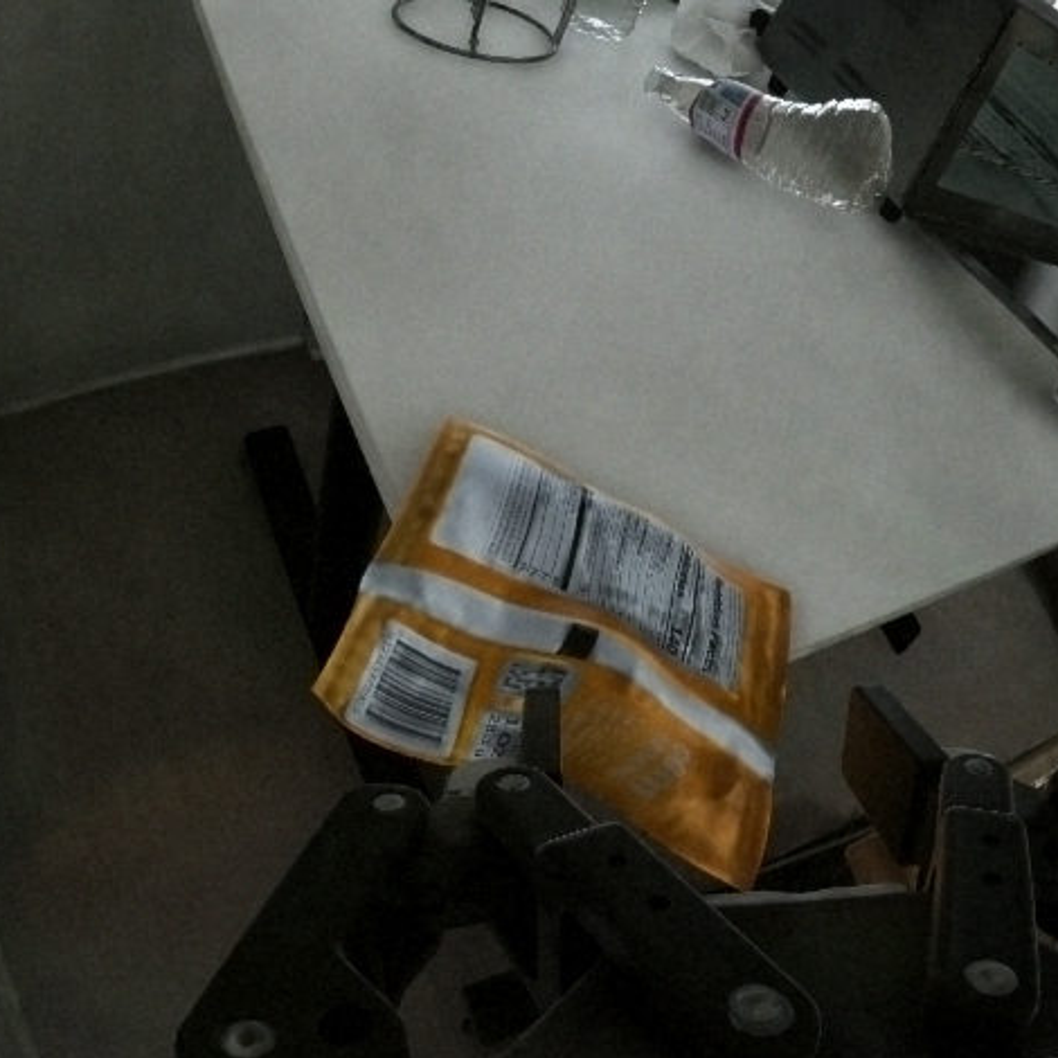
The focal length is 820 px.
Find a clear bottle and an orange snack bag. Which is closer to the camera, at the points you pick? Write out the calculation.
Clear bottle: at (746, 124), depth ~ 45.3 cm
Orange snack bag: at (514, 554), depth ~ 25.4 cm
Compare the depths: 25.4 < 45.3
Closer: orange snack bag
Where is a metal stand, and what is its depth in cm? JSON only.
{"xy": [559, 32], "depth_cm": 48.3}
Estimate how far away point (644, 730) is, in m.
0.234
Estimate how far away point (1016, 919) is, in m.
0.078
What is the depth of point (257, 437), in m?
1.115
